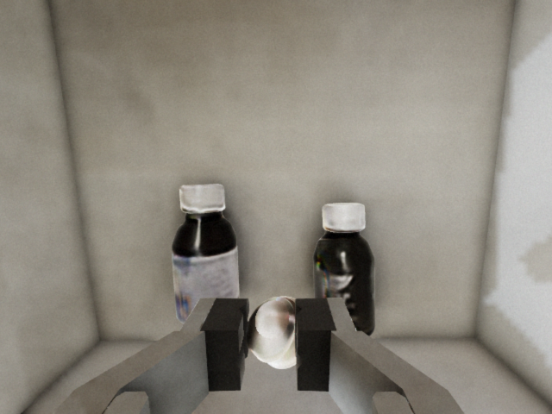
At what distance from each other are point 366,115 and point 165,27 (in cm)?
16.2

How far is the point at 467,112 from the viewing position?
0.587ft

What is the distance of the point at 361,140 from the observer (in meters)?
0.185

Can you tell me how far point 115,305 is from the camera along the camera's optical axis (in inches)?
8.50

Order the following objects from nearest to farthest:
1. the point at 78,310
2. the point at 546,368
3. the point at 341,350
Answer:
1. the point at 341,350
2. the point at 546,368
3. the point at 78,310

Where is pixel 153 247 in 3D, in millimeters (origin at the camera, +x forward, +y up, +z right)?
(206, -34, -101)

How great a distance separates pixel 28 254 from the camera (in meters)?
0.164

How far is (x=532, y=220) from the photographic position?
0.513ft

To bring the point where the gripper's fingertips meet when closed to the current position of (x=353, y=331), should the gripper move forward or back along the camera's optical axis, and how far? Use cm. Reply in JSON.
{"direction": "back", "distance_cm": 2.2}

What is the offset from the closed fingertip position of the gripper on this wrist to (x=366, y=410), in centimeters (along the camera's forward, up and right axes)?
(-2.9, -0.7, 2.0)

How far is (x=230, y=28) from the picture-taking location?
177 millimetres

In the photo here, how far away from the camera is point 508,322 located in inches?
6.89

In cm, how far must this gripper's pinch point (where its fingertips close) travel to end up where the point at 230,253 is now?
10.1

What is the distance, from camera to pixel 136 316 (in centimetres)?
21.7

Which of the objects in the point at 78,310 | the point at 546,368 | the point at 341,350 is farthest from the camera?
the point at 78,310

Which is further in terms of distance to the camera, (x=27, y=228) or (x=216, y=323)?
(x=27, y=228)

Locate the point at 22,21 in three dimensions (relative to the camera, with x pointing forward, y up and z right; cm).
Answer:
(16.3, 12.0, -16.3)

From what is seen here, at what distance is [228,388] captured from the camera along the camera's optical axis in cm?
6.3

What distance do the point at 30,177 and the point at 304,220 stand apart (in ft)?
0.623

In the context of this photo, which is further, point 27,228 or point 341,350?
point 27,228

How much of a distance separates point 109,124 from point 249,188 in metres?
0.117

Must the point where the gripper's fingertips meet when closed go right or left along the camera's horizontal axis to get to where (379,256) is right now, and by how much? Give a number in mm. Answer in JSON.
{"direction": "right", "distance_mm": 88}

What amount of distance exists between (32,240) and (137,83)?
13.0 centimetres

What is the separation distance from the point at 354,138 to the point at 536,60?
0.124 meters

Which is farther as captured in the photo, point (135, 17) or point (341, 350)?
point (135, 17)

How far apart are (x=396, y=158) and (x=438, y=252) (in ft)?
0.288

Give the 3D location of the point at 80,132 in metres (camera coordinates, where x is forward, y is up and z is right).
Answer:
(0.193, 0.058, -0.151)
